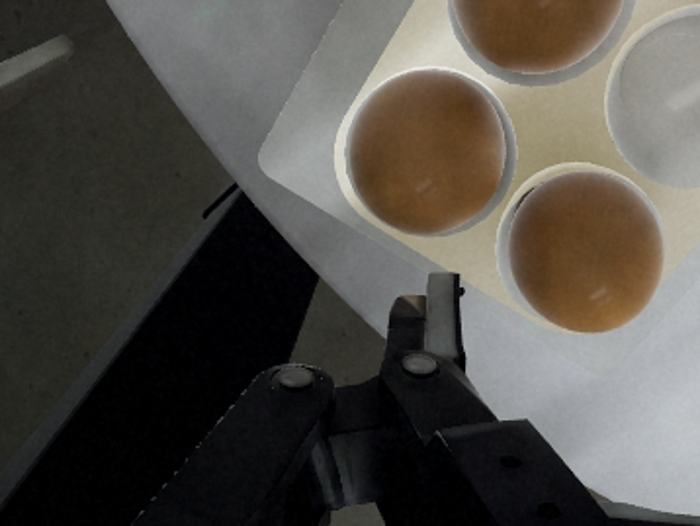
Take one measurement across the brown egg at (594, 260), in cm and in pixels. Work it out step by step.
Actual span ≈ 4.6 cm
Opposite edges: (528, 193), (642, 308)
Apparent span = √((642 − 528)² + (308 − 193)²) = 162 px
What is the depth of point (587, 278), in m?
0.198
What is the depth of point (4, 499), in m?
0.226
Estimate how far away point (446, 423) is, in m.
0.108
